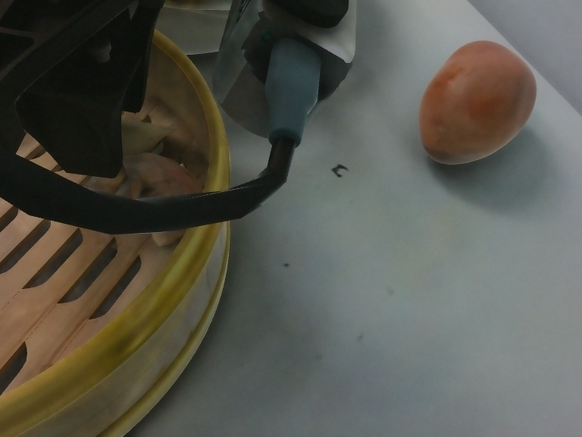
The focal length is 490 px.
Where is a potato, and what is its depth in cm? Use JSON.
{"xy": [482, 118], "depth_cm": 25.8}
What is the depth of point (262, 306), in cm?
22.2
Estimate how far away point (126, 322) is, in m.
0.137
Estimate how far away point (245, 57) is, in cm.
9.6
